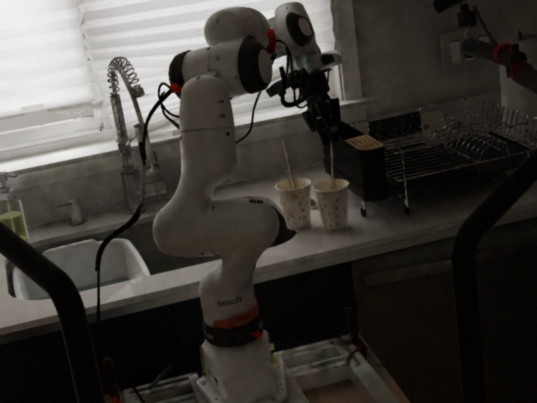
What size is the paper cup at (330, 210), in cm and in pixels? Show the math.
True span ≈ 13.2 cm
Edges: (330, 179), (330, 232)
Span in pixels = 232 - 179 = 53 px
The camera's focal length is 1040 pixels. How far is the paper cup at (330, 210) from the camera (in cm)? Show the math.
Depth = focal length * true span / span in pixels = 1040 * 13.2 / 53 = 259.0 cm
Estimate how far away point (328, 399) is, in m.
2.13
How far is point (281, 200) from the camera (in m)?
2.53
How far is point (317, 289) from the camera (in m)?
2.45
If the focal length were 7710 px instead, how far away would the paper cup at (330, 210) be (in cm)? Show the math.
Depth = focal length * true span / span in pixels = 7710 * 13.2 / 53 = 1920.2 cm
